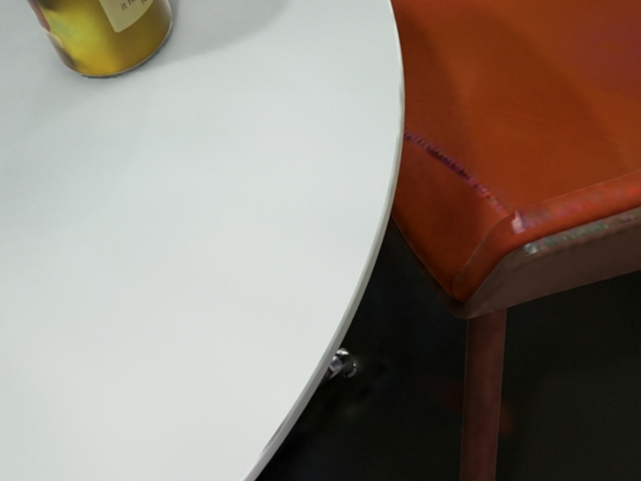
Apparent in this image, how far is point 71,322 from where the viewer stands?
2.226ft

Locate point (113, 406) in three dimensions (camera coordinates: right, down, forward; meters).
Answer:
(-0.116, 0.093, 0.637)

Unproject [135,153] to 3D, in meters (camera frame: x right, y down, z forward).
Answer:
(-0.122, -0.057, 0.750)

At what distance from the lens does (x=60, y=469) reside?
62.1 cm

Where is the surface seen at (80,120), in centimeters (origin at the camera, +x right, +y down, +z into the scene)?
(-16.5, -8.2, 78.0)

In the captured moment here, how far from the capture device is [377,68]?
0.745m

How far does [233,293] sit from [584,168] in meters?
0.455

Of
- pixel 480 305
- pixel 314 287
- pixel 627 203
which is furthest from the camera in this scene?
pixel 480 305

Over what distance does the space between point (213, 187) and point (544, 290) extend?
14.20 inches

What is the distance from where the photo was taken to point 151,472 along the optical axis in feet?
1.991

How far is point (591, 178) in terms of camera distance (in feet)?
3.284

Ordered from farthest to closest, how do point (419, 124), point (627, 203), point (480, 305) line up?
point (419, 124) > point (480, 305) > point (627, 203)

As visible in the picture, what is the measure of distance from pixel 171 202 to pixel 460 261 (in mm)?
354

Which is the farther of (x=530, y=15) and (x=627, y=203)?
(x=530, y=15)

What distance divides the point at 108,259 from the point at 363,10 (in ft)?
0.809

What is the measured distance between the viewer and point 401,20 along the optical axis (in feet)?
3.826

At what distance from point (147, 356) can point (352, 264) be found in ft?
0.424

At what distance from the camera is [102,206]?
72.8cm

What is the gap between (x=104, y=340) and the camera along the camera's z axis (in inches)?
26.19

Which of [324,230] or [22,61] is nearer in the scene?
[324,230]

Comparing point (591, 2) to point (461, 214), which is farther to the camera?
point (591, 2)

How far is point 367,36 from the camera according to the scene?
2.510 feet

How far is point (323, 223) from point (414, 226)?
36.6 cm
